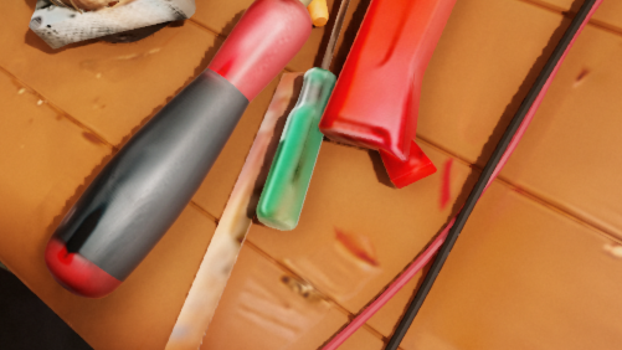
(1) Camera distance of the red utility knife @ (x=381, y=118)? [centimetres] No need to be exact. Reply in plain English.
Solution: 27 centimeters.
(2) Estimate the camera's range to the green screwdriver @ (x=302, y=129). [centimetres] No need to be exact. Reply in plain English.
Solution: Estimated at 28 centimeters.
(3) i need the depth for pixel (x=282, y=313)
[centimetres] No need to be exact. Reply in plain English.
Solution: The camera is 27 centimeters from pixel (x=282, y=313).
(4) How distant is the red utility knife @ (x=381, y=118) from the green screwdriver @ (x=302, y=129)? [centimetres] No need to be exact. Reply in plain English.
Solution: About 3 centimeters, straight-line.
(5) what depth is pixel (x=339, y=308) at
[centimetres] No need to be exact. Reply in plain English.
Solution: 26 centimeters, roughly.
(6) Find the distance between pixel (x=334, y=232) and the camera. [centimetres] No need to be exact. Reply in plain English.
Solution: Roughly 27 centimeters from the viewpoint.
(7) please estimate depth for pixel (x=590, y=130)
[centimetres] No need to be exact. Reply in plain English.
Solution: Maybe 25 centimeters.
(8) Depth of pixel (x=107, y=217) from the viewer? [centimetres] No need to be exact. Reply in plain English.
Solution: 27 centimeters or so.
